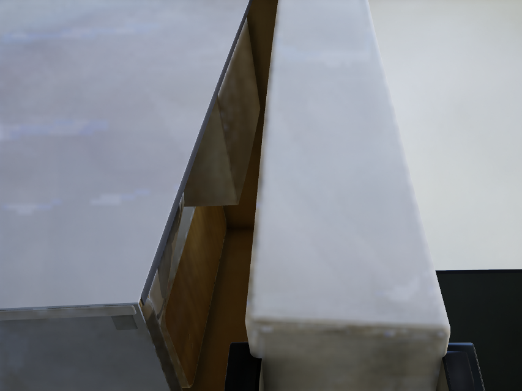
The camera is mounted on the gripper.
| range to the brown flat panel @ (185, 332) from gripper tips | 0.342m |
